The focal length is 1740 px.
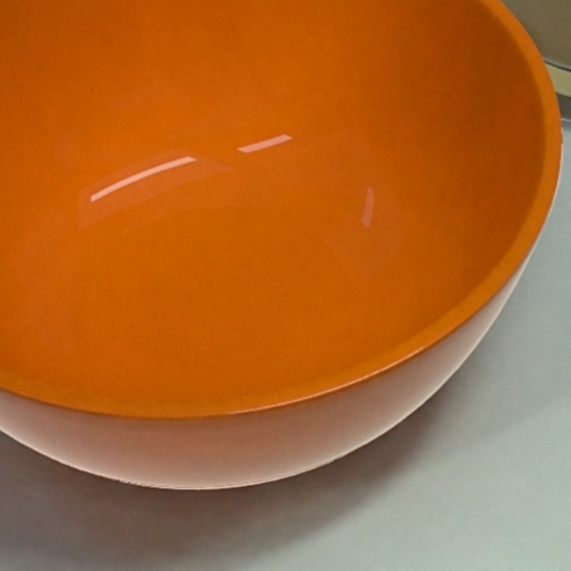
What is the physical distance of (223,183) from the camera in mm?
337

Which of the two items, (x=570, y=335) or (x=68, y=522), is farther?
(x=570, y=335)

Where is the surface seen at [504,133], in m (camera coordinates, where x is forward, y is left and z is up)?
(0.299, -0.038, 0.026)

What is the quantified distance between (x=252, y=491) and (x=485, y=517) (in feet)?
0.132

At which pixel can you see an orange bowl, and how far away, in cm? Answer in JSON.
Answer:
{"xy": [285, 126], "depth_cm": 33.6}

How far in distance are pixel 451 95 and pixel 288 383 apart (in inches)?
2.35

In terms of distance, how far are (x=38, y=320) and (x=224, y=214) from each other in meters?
0.043

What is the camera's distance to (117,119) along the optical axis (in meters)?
0.335

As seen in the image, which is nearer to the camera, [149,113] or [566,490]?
[566,490]

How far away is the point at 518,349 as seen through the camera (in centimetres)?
31.8

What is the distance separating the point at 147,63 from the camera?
334 millimetres

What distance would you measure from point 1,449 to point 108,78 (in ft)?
0.245

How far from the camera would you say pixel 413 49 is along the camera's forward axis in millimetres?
318

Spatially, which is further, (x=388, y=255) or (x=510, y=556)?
(x=388, y=255)

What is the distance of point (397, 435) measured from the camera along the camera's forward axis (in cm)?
30.7

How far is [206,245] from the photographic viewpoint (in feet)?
1.081

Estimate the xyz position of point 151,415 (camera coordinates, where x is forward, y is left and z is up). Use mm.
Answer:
(244, 19, -18)

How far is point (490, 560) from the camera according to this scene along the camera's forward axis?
0.289 meters
